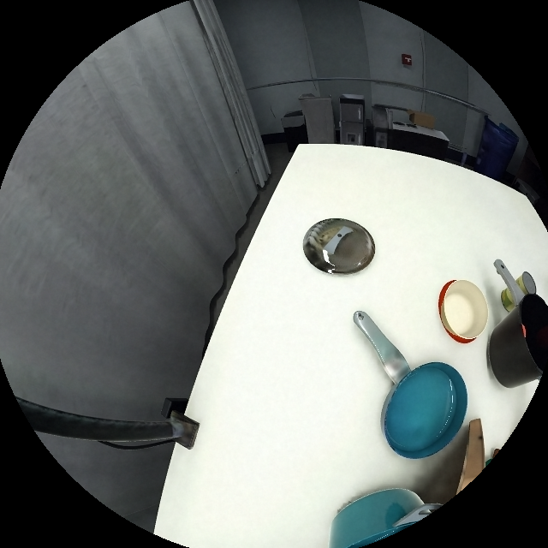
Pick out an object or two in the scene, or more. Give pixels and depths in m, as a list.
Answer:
- blue pan (420, 403): 0.152 m
- cream bowl (463, 313): 0.183 m
- black pot (497, 263): 0.148 m
- glass pot lid (348, 244): 0.277 m

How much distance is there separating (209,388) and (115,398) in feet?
1.923

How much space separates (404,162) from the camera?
392 mm

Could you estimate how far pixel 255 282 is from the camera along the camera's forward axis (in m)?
0.294

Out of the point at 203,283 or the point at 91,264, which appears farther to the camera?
the point at 203,283

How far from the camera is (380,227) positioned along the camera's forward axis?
11.73 inches

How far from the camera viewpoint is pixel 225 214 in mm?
1213

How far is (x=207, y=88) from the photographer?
728 mm

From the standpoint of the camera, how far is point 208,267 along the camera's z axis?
1018mm

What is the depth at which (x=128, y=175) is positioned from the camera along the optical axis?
48.2cm

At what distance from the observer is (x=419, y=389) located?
6.39 inches

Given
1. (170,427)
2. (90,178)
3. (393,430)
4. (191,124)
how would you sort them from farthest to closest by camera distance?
1. (191,124)
2. (90,178)
3. (170,427)
4. (393,430)

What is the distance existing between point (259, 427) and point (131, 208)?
73.9 centimetres

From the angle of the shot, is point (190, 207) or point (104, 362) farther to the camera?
point (190, 207)

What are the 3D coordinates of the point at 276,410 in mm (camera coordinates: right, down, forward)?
(4, 161, 194)

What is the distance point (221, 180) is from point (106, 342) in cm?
101.9

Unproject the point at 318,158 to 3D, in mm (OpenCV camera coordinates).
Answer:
(117, -306, 455)

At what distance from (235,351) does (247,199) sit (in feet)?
4.519
